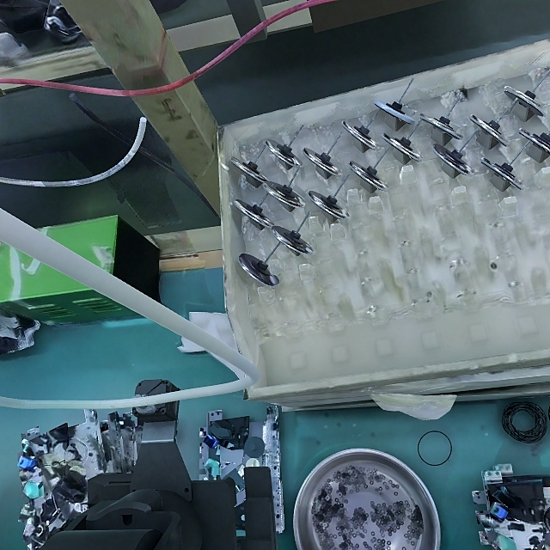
<question>Where along the depth axis is the thin white cord at (126, 160), counting from the camera, in meters? A rough figure will do.</question>
<answer>0.37 m.</answer>
<question>Give the 3D distance separating the red cable at (127, 92) and the flywheel at (459, 163). [meters] A rough figure will do.</question>
<answer>0.25 m.</answer>
<question>What distance is the pale strip at (20, 239) from the camera at, in meters? A rough figure will do.</question>
<answer>0.10 m.</answer>
<question>From this vantage point, how far off is the red cable at (127, 92), in meters? A rough figure will do.</question>
<answer>0.37 m.</answer>
<question>Need to know the nearer one: the flywheel at (459, 163) or the metal dish at (432, 534).</question>
<answer>The flywheel.</answer>
